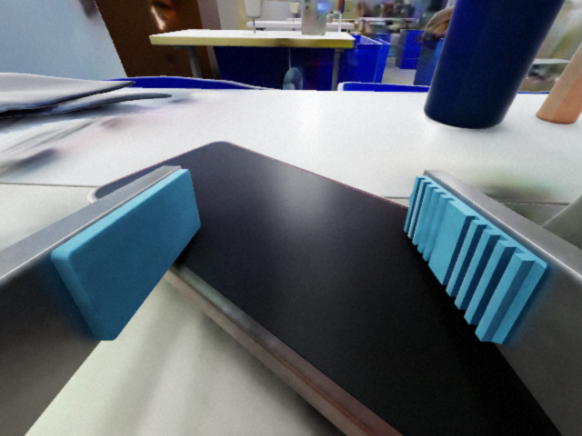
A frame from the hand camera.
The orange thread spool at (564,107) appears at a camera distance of 20.8 cm.
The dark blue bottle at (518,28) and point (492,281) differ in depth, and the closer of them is point (492,281).
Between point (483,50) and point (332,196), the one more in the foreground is point (332,196).
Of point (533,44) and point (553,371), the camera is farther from point (533,44).
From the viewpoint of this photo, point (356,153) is 17.5 cm away.
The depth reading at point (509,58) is 17.0 cm.
